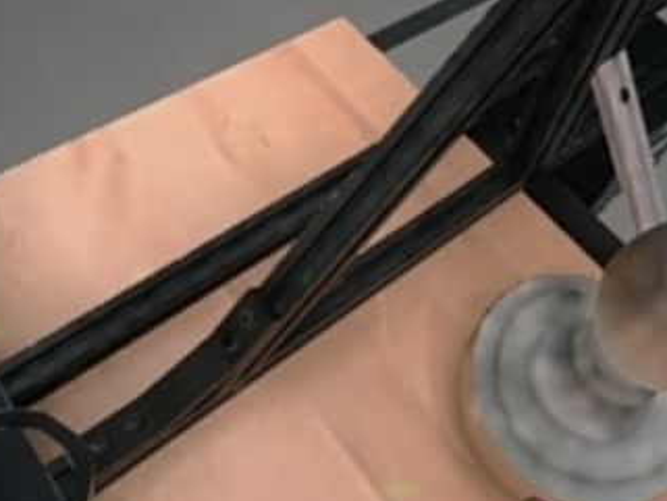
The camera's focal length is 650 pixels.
Q: From where the camera stands, is the point at (404, 40) or the point at (512, 447) closer?
A: The point at (512, 447)
Q: how far away is the point at (52, 119) from the camera in this shot
In m, please.
A: Roughly 1.46 m
Q: Give an estimate of the distance between the point at (412, 479) and the point at (404, 40). In m, please.
A: Roughly 1.46 m
Q: Work out how far the point at (412, 479) is from the camera's viewpoint. In m, please.
A: Roughly 0.33 m
Q: The point at (111, 456) is it farther from camera than the point at (121, 44)? Reply YES or NO.
A: NO
